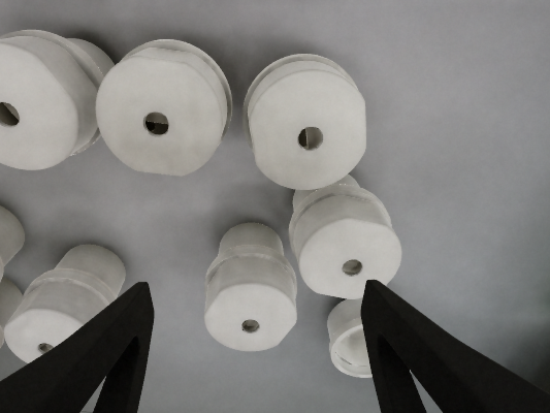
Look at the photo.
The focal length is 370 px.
[request] What's the distance to the white lamp holder cap near (360, 229) from the camera position?
[reply] 156 millimeters
[request] the point at (246, 235) vs the point at (106, 139), which is further away
[reply] The point at (246, 235)
[request] Depth of the point at (261, 106) from the viewer?
[reply] 130 millimeters
[request] How far does the point at (480, 43) lie from the point of view of this shot?
[reply] 183 millimeters
[request] How far away does the point at (127, 223) sit from the point where this was shot?
[reply] 220 millimeters
[request] Tell me the distance from the viewpoint to the point at (301, 324).
[reply] 267 millimeters
